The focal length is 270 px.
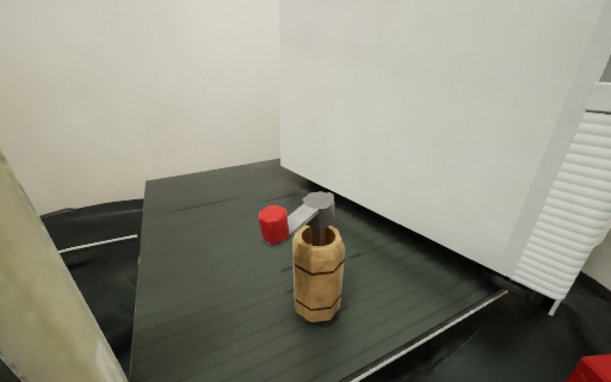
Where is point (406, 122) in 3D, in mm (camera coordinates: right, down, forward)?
(112, -76, 302)

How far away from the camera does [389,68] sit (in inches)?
11.78

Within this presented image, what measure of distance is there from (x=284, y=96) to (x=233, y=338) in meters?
0.367

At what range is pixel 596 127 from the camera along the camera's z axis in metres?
0.192

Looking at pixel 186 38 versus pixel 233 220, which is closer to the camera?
pixel 233 220

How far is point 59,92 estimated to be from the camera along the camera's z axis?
0.702 meters

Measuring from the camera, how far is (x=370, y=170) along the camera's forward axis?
0.362 meters

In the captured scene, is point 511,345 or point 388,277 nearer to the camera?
point 388,277

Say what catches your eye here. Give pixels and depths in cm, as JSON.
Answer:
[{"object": "crank", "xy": [278, 222], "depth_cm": 16.8}, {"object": "grinder", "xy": [322, 277], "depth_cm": 22.9}]

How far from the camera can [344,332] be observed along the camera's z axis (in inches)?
10.27

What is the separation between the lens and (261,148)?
3.451 ft

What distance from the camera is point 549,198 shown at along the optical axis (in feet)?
0.733

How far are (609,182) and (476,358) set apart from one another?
32.8 cm

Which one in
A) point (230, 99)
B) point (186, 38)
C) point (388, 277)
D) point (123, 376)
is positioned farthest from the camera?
point (230, 99)

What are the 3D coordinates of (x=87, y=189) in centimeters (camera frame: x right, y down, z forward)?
(-65.1, -0.5, 81.4)

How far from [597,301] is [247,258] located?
24.11 inches

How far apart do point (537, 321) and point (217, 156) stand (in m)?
0.938

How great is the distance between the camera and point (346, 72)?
13.65 inches
